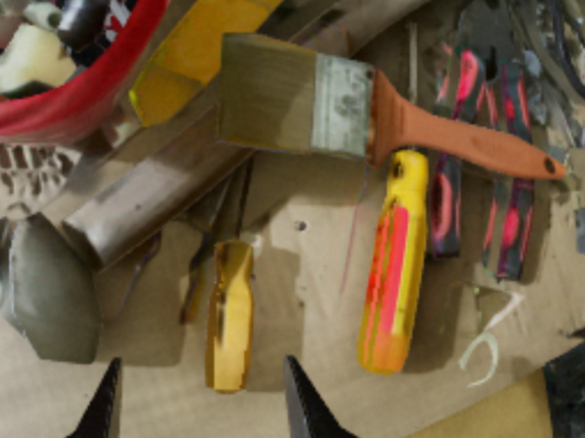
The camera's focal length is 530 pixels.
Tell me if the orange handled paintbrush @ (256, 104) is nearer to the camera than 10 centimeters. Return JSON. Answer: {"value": false}
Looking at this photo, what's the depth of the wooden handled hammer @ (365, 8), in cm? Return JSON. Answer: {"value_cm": 25.3}
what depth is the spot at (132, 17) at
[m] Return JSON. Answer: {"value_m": 0.175}
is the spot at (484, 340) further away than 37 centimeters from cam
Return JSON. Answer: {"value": false}
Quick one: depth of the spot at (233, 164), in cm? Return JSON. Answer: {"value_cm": 23.3}
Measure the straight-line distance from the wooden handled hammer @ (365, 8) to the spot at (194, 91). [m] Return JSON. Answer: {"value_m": 0.097}
